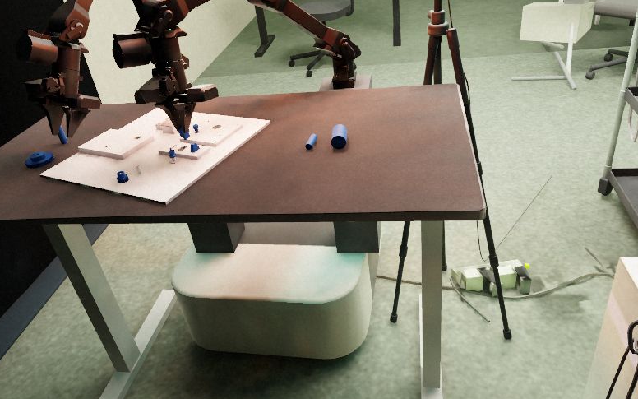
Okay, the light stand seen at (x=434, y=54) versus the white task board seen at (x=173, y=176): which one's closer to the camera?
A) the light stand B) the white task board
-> B
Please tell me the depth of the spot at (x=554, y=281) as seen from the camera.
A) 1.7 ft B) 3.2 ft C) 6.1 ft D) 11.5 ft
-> C
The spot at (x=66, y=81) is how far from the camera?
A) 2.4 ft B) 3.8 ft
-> B
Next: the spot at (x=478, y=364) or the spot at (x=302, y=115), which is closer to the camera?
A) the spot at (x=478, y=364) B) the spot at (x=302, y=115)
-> B
